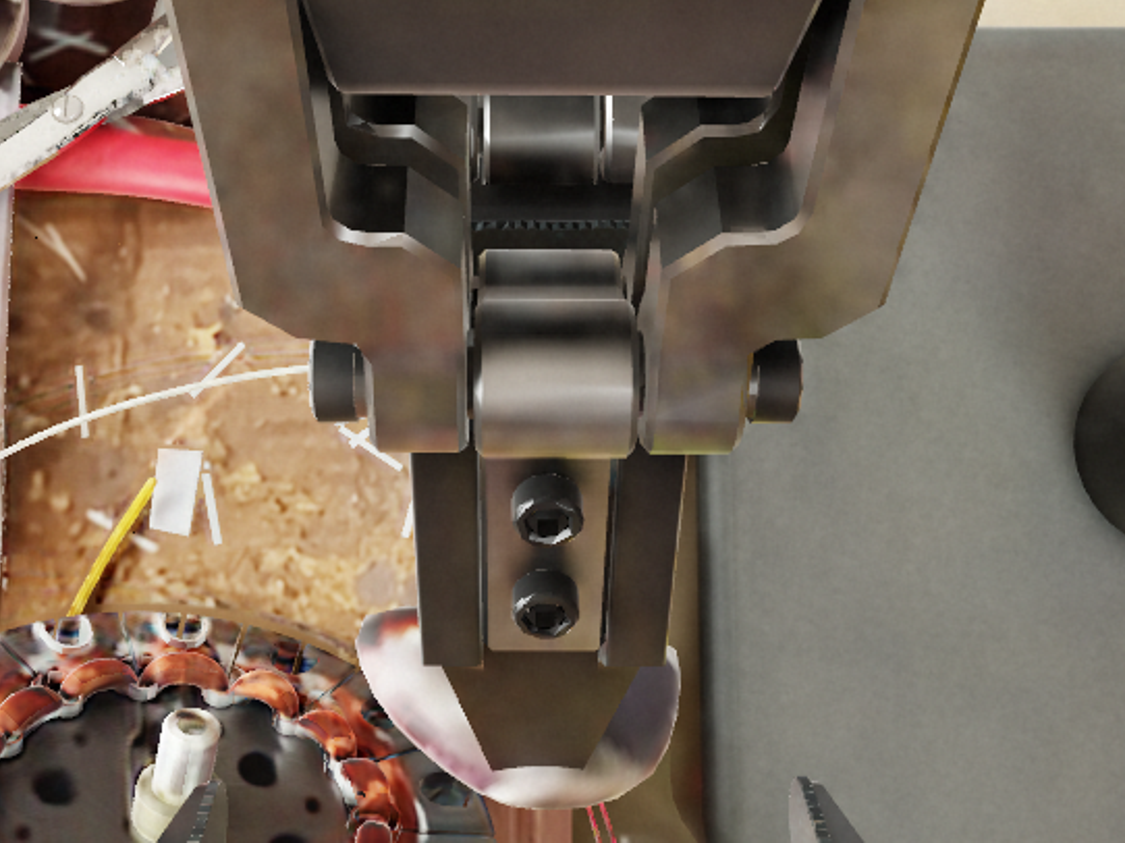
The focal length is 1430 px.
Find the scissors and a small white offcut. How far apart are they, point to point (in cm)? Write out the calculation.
Scissors: pixel (133, 67), depth ≈ 35.7 cm
Small white offcut: pixel (175, 482), depth ≈ 35.4 cm
Gap in the image plane ≈ 10.4 cm
Depth gap = 35.7 - 35.4 = 0.3 cm
Total distance = √(gap in the image plane² + depth gap²) = √(10.4² + 0.3²) = 10.4 cm
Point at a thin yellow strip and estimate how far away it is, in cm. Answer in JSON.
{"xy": [111, 545], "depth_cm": 35.1}
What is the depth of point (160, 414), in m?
0.359
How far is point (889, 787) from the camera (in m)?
0.860
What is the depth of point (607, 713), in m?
0.133
